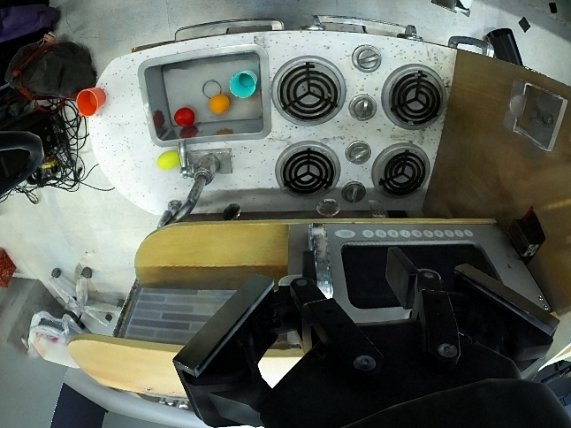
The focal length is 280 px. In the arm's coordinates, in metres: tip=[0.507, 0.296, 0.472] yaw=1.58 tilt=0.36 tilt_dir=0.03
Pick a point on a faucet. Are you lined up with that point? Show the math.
Faucet: pixel (163, 220)
Going straight down, the gripper lands at: (313, 98)
Error right in the image ≈ -0.271 m
Error up in the image ≈ -0.154 m
Image right, in the arm's axes = (cos(yaw), sin(yaw)) = (cos(1.58), sin(1.58)) = (-0.009, 1.000)
Image up, in the arm's axes = (-sin(yaw), cos(yaw)) = (-1.000, -0.009)
Move = error right × image right + error up × image up = -0.271 × (-0.009, 1.000) + (-0.154) × (-1.000, -0.009) = (0.156, -0.270) m
Target = tip + move = (0.507, 0.296) + (0.156, -0.270) = (0.663, 0.026) m
Distance to move = √(0.156² + (-0.270)²) = 0.312 m
Lined up (within 0.02 m)? 0.312 ≥ 0.02, so no
